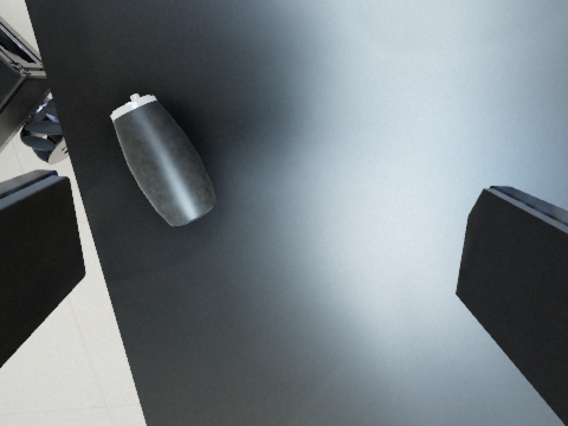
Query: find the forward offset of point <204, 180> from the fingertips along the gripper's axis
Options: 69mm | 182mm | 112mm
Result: 69mm
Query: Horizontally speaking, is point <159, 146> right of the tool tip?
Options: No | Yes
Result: No
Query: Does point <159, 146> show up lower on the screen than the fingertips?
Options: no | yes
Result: no
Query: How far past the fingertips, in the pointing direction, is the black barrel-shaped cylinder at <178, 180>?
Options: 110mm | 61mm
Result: 61mm
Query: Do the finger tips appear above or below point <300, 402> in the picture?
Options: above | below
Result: above
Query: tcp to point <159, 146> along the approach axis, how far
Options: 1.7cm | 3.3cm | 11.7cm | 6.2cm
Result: 6.2cm
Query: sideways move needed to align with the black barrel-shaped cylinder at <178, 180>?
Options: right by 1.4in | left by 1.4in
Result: left by 1.4in
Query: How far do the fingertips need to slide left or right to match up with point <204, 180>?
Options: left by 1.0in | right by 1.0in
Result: left by 1.0in
